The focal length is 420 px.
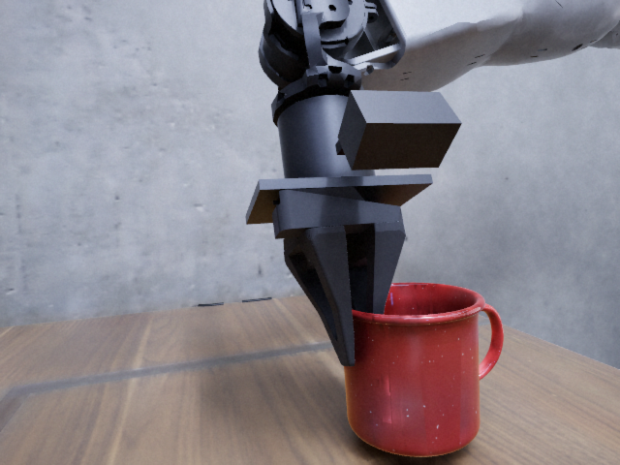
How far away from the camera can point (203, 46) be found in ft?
1.995

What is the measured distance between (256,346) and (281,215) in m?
0.257

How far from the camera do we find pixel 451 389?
8.94 inches

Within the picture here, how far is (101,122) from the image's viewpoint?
57.5 centimetres

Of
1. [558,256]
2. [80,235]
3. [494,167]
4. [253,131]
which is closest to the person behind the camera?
[80,235]

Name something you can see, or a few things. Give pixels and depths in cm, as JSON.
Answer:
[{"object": "red cup", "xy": [410, 371], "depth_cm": 22.4}]

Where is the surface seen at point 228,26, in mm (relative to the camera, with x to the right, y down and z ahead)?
(-119, -299, 616)

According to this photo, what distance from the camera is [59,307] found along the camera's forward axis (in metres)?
0.571

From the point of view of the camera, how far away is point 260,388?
1.122 feet

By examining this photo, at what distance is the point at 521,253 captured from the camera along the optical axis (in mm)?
783

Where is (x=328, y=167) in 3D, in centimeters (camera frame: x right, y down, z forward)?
(1.1, -3.7, 24.0)

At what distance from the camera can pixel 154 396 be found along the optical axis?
1.101 feet

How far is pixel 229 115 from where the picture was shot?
0.622 m

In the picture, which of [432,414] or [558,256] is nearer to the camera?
[432,414]

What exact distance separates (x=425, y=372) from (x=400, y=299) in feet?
0.268

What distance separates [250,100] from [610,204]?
2.390 feet

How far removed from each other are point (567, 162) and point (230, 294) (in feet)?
2.196

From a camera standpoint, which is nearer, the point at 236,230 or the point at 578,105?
the point at 236,230
